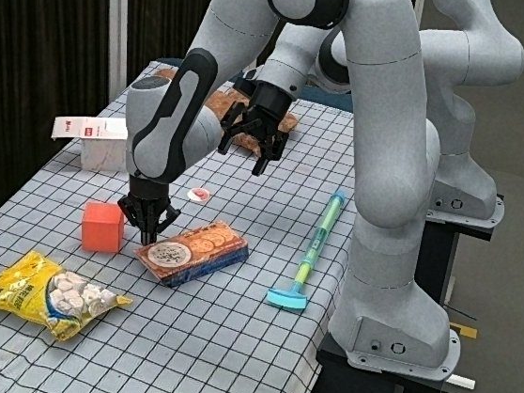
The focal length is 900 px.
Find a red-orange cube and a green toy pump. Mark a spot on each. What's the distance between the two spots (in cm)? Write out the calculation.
Red-orange cube: pixel (100, 222), depth ~ 172.2 cm
Green toy pump: pixel (331, 211), depth ~ 187.4 cm
Gap in the image plane ~ 46.1 cm
Depth gap = 187.4 - 172.2 = 15.2 cm
Straight-line distance = sqrt(gap in the image plane**2 + depth gap**2) = sqrt(46.1**2 + 15.2**2) = 48.5 cm
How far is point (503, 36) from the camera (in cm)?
178.4
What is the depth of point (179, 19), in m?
2.62
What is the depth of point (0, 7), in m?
2.39
